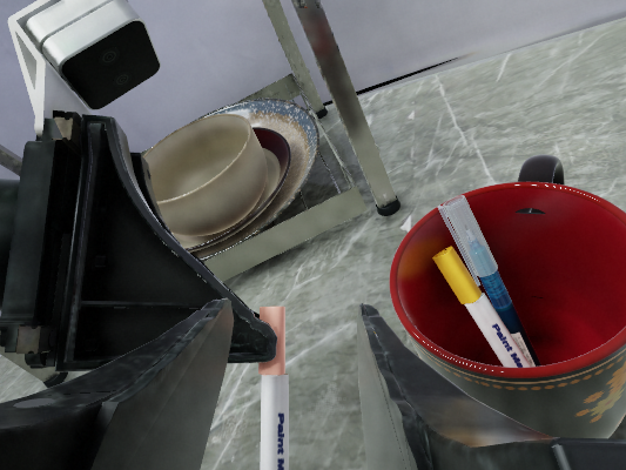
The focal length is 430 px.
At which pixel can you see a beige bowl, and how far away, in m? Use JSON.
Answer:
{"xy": [194, 178], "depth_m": 0.525}

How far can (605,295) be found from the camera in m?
0.218

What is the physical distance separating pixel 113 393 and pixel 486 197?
199 mm

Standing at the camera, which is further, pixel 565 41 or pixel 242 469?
pixel 565 41

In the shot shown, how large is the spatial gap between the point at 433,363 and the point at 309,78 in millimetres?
506

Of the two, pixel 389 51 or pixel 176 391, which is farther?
pixel 389 51

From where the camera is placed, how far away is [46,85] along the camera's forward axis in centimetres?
17.0

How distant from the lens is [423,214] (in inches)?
16.18

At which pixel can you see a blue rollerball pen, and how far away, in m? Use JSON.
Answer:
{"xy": [490, 281], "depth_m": 0.223}

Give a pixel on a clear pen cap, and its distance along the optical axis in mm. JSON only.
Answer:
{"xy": [456, 210], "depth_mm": 213}

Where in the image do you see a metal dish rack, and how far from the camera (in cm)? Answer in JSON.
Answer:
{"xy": [375, 175], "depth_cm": 40.4}

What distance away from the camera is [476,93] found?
518 millimetres

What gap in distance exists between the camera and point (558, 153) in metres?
0.395

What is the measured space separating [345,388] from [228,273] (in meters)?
0.177

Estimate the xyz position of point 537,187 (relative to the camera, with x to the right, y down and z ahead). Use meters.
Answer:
(0.110, -0.023, 0.209)

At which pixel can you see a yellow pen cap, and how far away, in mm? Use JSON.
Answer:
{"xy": [458, 270], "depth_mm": 226}

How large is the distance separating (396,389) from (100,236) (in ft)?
0.483

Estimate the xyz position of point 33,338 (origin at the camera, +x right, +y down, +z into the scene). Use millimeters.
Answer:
(-93, 35, 146)

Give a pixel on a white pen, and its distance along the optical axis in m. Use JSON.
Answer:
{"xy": [492, 330], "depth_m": 0.227}

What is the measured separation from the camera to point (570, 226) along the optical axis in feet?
0.695

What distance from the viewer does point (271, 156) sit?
51.3cm

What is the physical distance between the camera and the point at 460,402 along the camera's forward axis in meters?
0.076

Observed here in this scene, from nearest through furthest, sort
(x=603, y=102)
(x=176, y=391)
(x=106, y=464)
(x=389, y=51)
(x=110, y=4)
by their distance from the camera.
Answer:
1. (x=106, y=464)
2. (x=176, y=391)
3. (x=110, y=4)
4. (x=603, y=102)
5. (x=389, y=51)
